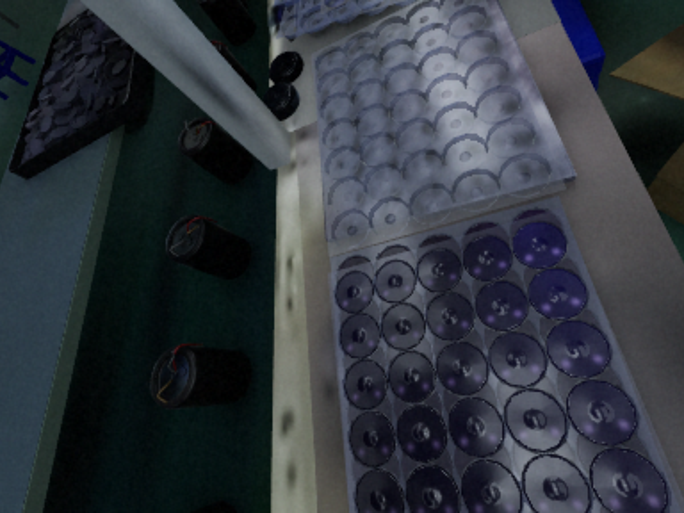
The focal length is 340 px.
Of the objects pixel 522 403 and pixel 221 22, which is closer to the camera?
pixel 522 403

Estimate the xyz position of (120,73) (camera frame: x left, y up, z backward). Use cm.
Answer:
(44.3, 37.2, -73.1)

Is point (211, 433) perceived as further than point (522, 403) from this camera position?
Yes

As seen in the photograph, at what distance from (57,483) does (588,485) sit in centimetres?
64.8

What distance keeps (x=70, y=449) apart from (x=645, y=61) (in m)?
1.272

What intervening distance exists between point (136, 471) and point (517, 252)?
0.524m

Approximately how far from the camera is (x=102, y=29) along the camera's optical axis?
876mm

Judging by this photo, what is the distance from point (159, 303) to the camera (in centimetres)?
53.5

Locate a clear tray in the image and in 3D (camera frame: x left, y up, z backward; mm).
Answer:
(586, 449), at (-178, -139, -226)

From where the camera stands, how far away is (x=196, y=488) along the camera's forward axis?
0.404 meters

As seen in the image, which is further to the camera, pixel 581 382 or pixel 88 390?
pixel 88 390

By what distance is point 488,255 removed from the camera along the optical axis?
0.301 meters

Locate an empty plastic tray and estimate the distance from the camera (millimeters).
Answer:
[453,200], 330 millimeters

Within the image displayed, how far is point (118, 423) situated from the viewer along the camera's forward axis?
49.2cm

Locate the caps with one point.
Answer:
[608, 472]

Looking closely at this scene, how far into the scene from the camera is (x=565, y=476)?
228 millimetres

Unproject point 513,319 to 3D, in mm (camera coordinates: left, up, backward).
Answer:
(-150, -54, -275)

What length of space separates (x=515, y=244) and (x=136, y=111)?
750 mm

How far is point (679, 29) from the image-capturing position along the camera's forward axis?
66.2cm

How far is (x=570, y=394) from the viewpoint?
0.241 meters
